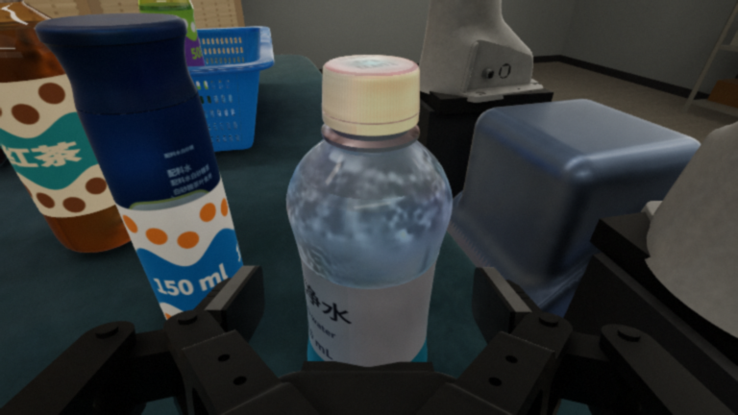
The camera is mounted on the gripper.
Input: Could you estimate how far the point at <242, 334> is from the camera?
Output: 12.3cm, roughly.
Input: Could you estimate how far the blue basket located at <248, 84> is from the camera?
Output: 39.6cm, roughly.
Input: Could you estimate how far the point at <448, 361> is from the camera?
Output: 20.9cm, roughly.
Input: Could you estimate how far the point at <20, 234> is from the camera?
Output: 30.3cm, roughly.
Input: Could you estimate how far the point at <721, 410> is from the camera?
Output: 7.0cm, roughly.
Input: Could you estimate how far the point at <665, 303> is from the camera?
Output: 24.9cm, roughly.
